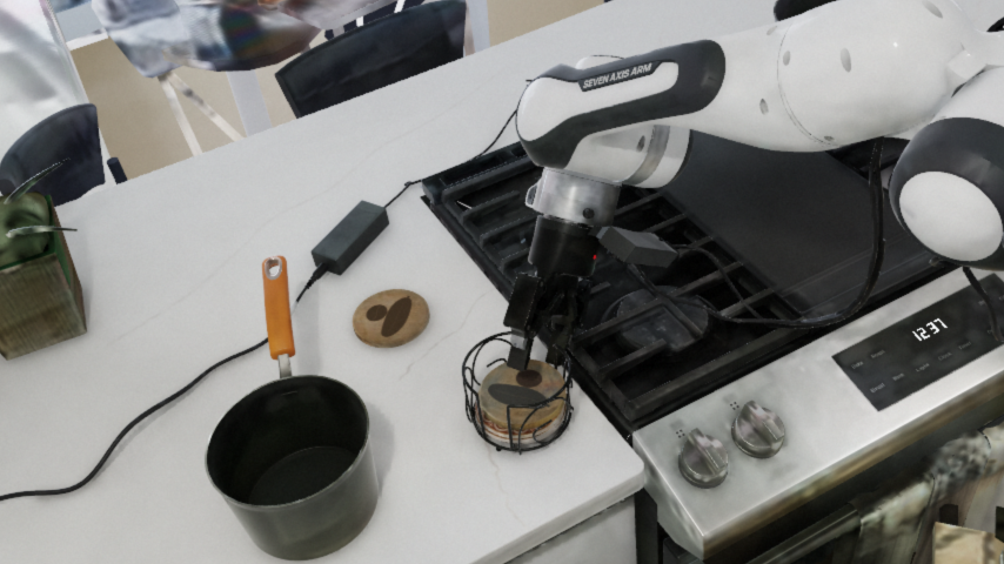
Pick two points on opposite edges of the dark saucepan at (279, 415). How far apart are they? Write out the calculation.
Real size ≈ 15.9 cm
Opposite edges: (204, 457), (342, 382)
Size in pixels = sqrt((342 - 204)^2 + (457 - 382)^2) = 157 px
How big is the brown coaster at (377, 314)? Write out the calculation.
Real size ≈ 10.1 cm
Opposite edges: (352, 318), (429, 318)
Size in pixels = 429 - 352 = 77 px
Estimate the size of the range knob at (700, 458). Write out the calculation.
Real size ≈ 5.3 cm
Opposite edges: (681, 447), (726, 473)
Size in pixels = sqrt((726 - 681)^2 + (473 - 447)^2) = 52 px
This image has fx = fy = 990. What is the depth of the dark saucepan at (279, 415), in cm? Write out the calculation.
Distance = focal length * real size / size in pixels = 990 * 15.9 / 157 = 100.3 cm
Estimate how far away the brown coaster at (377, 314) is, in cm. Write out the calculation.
Distance = focal length * real size / size in pixels = 990 * 10.1 / 77 = 129.9 cm
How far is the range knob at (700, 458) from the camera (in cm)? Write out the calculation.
Distance = focal length * real size / size in pixels = 990 * 5.3 / 52 = 100.9 cm
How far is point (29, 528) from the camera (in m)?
1.107
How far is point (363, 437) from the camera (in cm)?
107.4
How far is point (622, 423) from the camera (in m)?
1.103
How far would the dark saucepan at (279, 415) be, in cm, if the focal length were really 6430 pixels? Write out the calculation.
Distance = focal length * real size / size in pixels = 6430 * 15.9 / 157 = 651.2 cm
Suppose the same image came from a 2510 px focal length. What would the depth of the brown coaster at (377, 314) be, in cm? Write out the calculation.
Distance = focal length * real size / size in pixels = 2510 * 10.1 / 77 = 329.2 cm
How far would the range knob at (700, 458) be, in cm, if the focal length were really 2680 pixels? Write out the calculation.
Distance = focal length * real size / size in pixels = 2680 * 5.3 / 52 = 273.2 cm
